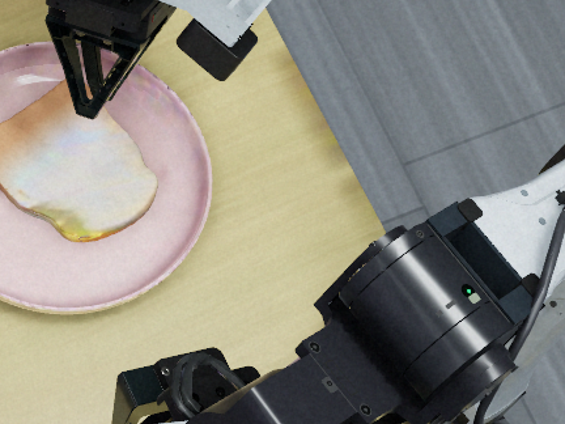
[request] Of the bread slice at <110, 189> and the spot at <461, 309>, which is a longer way from the camera?
[reply] The bread slice at <110, 189>
[request] Find the distance between the spot at <68, 338> and the bread slice at <110, 189>. I need it in cm.
[reply] Around 11cm
[request] For the spot at <118, 390> and the spot at <285, 70>, which is farther from the camera?
[reply] The spot at <285, 70>
[request] In this picture, how far from the camera is the spot at <15, 140> in cm?
[reply] Around 163cm
